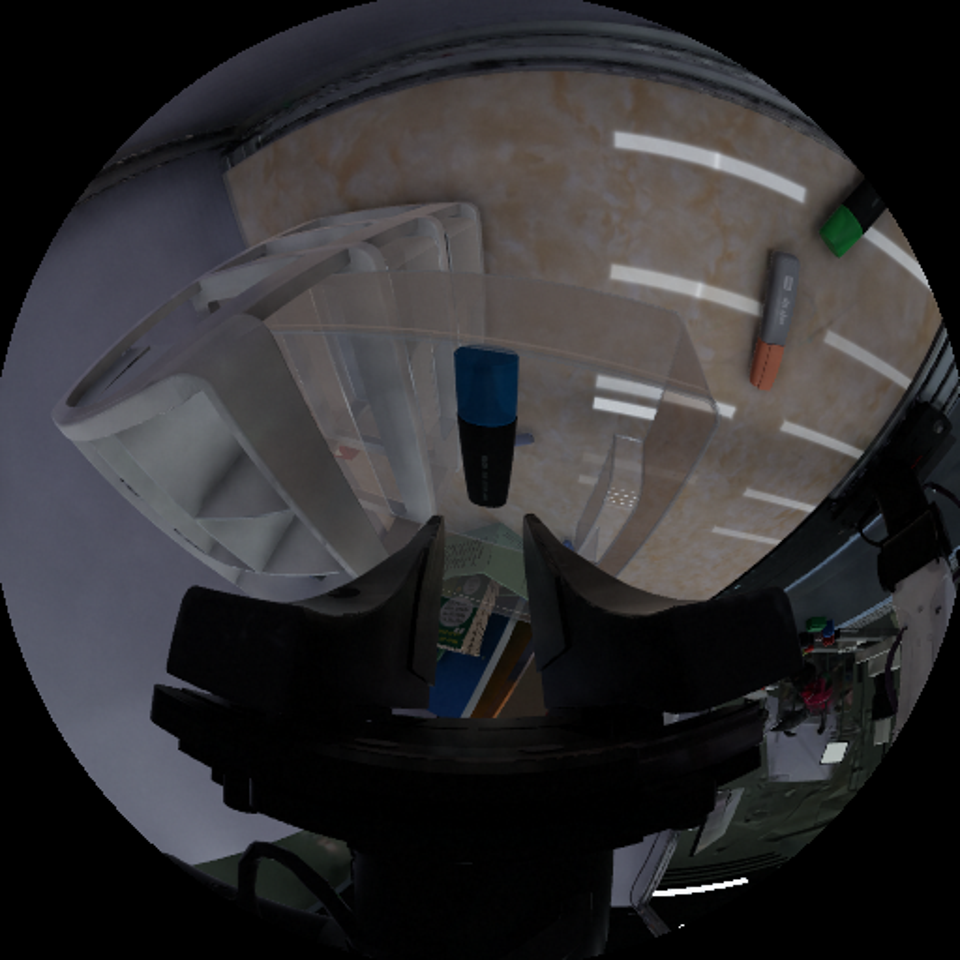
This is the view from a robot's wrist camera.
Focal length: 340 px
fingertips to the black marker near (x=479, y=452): 34 millimetres.
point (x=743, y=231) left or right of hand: Right.
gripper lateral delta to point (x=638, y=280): Right 114 millimetres.
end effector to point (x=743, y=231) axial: 140 millimetres.
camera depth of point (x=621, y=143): 123 millimetres.
